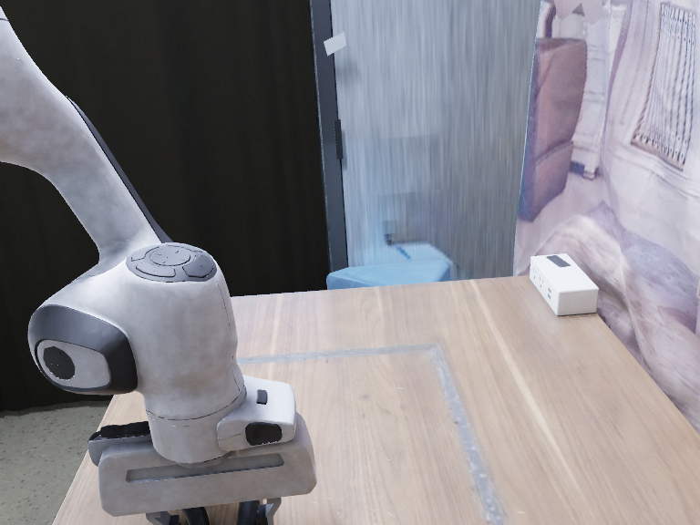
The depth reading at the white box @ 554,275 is 107cm.
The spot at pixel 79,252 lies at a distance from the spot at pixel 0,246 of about 25cm.
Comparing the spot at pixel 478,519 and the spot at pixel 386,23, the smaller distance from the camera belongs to the spot at pixel 478,519.
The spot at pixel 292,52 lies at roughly 202cm from the camera.
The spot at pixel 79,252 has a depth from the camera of 215cm.
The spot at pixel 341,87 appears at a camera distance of 212cm.
